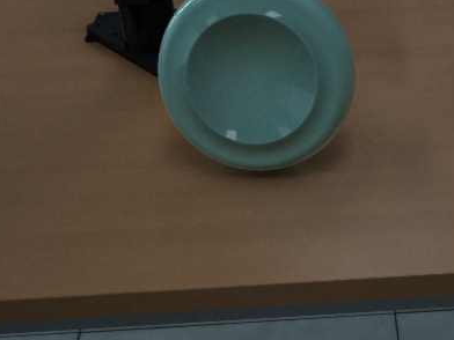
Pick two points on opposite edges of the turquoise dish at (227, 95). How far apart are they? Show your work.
Physical size ≈ 17.8 cm
Edge pixels: (157, 72), (355, 72)
Size in pixels = 355 − 157 = 198 px
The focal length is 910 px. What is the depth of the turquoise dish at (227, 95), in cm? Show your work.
Depth = focal length × physical size ÷ size in pixels = 910 × 17.8 ÷ 198 = 81.8 cm
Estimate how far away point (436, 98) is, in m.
0.953
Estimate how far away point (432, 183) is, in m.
0.830
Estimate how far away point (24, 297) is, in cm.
73.3
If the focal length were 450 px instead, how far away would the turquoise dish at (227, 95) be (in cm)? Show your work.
Depth = focal length × physical size ÷ size in pixels = 450 × 17.8 ÷ 198 = 40.5 cm
